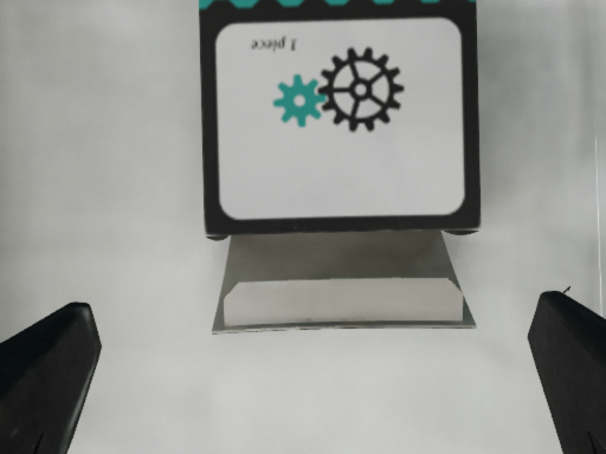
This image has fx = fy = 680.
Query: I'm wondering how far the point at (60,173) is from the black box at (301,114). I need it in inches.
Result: 3.3
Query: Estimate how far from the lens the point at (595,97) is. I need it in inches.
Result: 7.3
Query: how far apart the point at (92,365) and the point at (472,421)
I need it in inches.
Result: 4.7
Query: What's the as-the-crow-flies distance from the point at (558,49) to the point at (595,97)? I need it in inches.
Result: 0.7
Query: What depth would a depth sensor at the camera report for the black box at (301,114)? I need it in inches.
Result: 5.6
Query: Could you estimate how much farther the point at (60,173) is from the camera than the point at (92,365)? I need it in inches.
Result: 3.2
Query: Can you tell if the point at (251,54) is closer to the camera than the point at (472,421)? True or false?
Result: true
